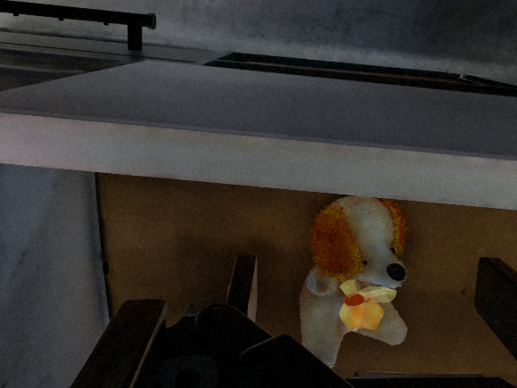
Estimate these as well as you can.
The end effector points straight at pixel (x=282, y=83) after shifting 31mm left and 70mm up.
The side offset from the fingertips to pixel (x=123, y=291) works out to 101mm left.
Centering the tool tip on pixel (x=91, y=261) calls for a sideways translation of 111mm left.
